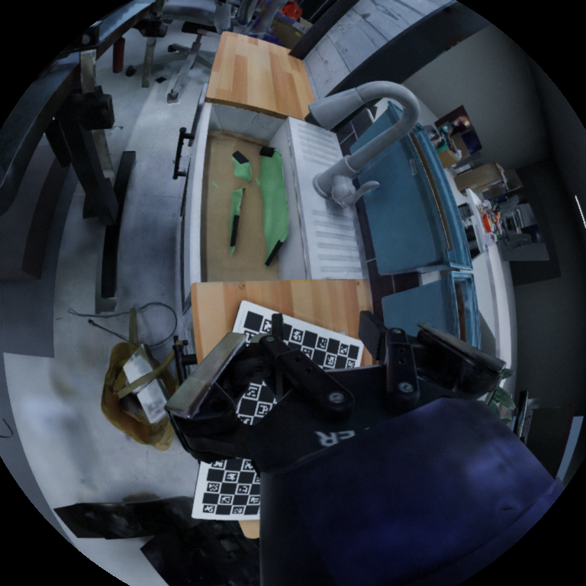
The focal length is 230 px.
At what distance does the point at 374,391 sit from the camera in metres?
0.08

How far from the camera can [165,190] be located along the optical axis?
2.480 ft

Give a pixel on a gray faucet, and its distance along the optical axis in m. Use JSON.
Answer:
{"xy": [333, 109], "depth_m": 0.182}

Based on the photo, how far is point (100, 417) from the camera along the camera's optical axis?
51.7 cm

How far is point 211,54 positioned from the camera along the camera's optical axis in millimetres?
796

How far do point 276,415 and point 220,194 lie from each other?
1.250 feet

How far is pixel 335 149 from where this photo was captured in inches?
15.90

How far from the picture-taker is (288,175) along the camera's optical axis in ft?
1.20

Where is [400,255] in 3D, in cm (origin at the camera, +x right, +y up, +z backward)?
(14.3, 5.0, -28.3)

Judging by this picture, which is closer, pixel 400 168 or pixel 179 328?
pixel 400 168

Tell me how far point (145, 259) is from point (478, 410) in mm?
880

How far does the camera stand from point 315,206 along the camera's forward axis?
0.35 m

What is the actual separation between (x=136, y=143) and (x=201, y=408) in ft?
3.74

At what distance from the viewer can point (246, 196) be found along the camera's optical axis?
390 millimetres

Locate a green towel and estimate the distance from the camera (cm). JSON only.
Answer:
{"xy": [273, 235], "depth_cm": 38.8}

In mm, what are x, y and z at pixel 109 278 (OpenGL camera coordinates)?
(-577, 47, -566)

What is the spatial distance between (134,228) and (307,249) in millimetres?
715

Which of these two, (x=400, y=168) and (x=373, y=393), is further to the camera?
(x=400, y=168)

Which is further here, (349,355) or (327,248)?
(327,248)
